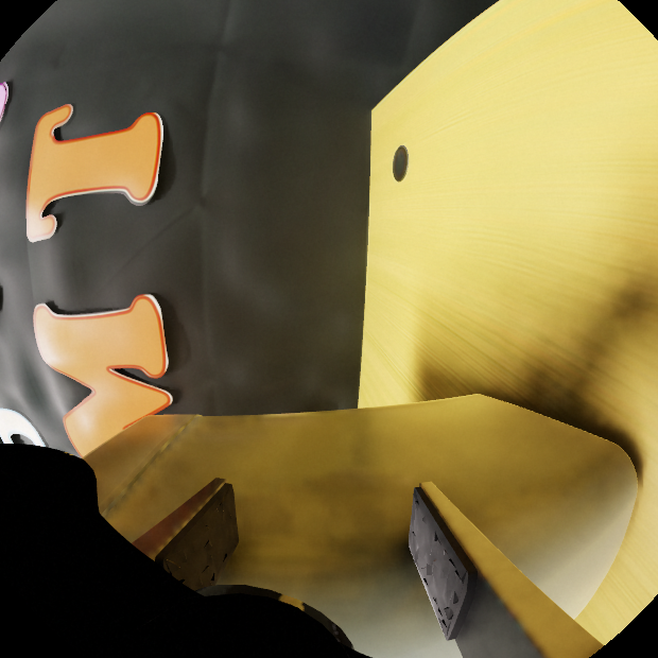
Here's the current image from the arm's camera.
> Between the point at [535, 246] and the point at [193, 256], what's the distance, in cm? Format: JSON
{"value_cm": 48.4}
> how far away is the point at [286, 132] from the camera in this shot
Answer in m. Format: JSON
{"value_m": 0.445}
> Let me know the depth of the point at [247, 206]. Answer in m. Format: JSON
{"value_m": 0.458}
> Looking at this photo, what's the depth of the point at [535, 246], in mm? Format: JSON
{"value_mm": 178}
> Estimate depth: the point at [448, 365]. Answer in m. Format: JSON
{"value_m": 0.318}
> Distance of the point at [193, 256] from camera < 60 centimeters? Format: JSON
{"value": true}
